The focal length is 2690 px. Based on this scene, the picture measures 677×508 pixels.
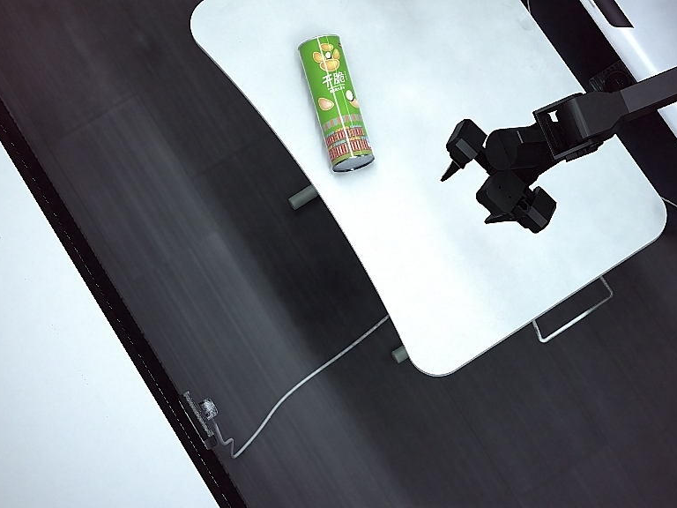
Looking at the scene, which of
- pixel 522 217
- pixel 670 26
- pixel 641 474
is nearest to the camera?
pixel 522 217

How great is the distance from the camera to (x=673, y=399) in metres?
4.756

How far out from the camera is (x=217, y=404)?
188.44 inches

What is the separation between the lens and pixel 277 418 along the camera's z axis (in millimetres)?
4776

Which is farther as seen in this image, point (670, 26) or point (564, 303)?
point (564, 303)

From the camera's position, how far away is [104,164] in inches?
193.07

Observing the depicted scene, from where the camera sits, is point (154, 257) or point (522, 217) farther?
point (154, 257)

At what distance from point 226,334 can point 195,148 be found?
35.3 centimetres

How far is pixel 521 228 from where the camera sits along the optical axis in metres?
4.160

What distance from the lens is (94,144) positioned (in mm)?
4914

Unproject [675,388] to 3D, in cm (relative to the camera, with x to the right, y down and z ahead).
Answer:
(59.8, 23.9, 476.1)

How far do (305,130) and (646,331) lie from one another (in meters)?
0.896

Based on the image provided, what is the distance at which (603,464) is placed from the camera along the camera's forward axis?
15.527 feet

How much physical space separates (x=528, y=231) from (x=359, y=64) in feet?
1.244

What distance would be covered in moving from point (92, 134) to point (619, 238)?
3.898 ft

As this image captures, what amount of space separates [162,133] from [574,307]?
815mm

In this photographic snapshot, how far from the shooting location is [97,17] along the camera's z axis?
4.974 m

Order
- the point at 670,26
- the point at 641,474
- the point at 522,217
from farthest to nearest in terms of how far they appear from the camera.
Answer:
the point at 641,474 > the point at 670,26 > the point at 522,217

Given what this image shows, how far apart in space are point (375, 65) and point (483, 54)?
17.0 cm

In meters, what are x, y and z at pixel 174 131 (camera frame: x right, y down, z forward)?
(-0.299, -0.223, 4.914)

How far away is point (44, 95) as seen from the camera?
16.210 feet

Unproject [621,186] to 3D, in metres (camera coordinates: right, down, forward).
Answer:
(0.439, -0.105, 4.170)

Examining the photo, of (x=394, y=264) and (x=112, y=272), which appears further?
(x=112, y=272)
